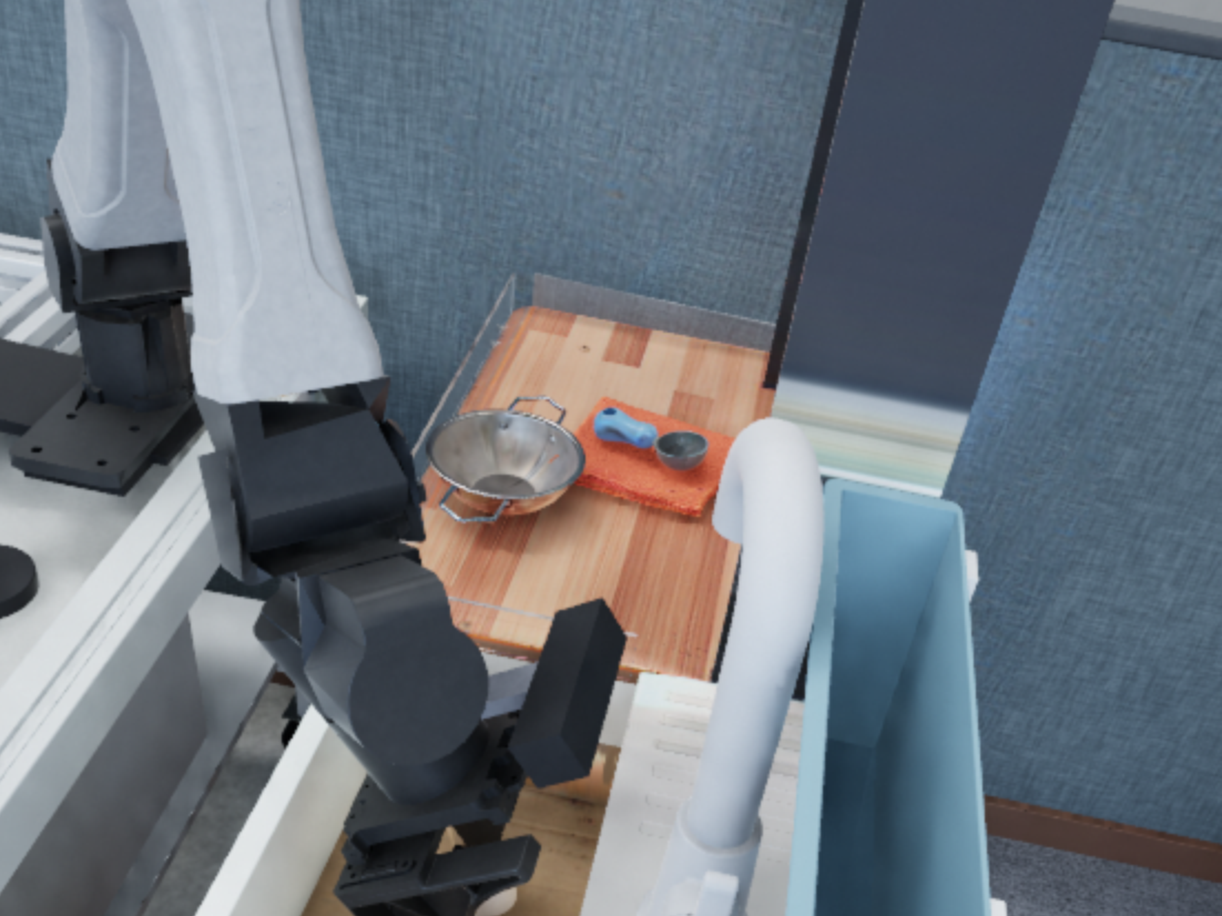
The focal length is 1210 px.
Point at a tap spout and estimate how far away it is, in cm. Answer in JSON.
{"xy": [761, 682], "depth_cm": 41.1}
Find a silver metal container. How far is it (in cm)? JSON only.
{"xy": [495, 480], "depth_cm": 76.7}
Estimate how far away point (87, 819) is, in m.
0.824
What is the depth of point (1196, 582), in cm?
109.9
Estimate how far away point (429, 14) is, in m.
0.922
